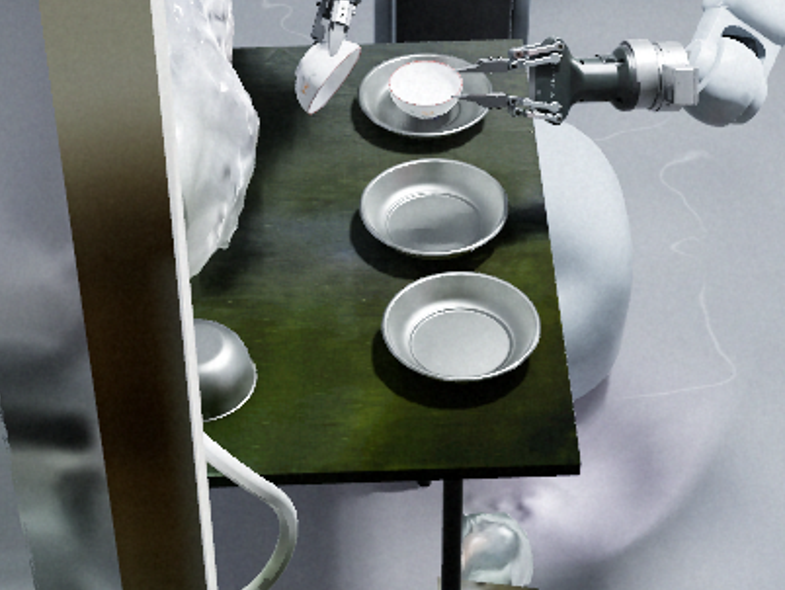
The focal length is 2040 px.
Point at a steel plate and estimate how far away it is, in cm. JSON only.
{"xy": [465, 333], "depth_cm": 216.8}
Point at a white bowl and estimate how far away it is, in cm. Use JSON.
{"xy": [438, 81], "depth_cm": 244.9}
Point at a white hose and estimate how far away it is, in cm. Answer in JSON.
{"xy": [262, 493], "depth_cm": 179.8}
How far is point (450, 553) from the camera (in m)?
2.214
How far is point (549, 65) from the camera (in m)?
2.177
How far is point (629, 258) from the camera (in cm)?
304.2
